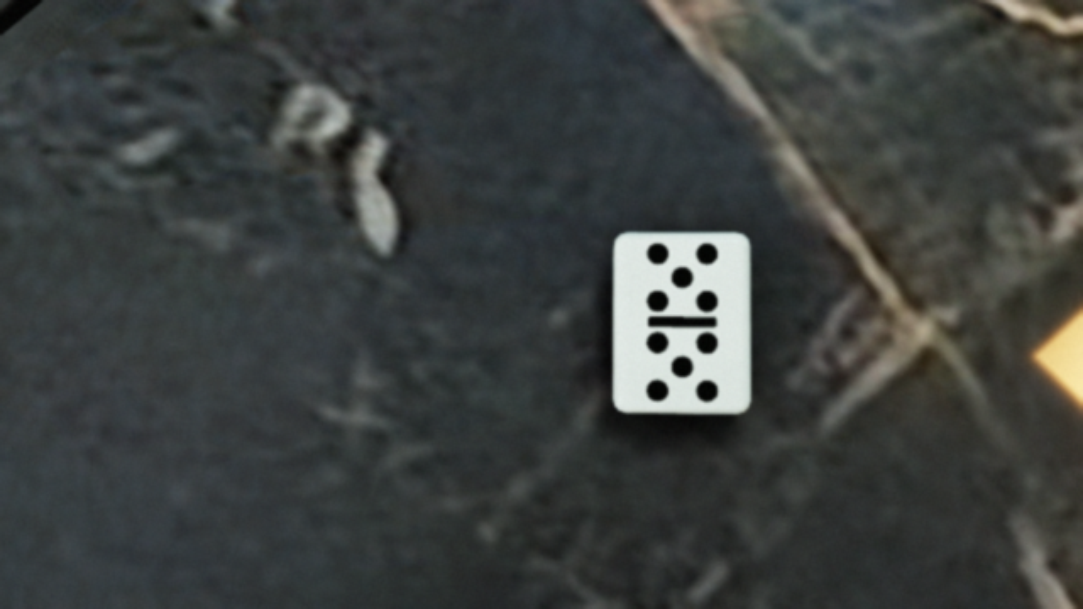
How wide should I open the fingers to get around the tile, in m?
0.022

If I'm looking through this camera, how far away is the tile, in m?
0.176

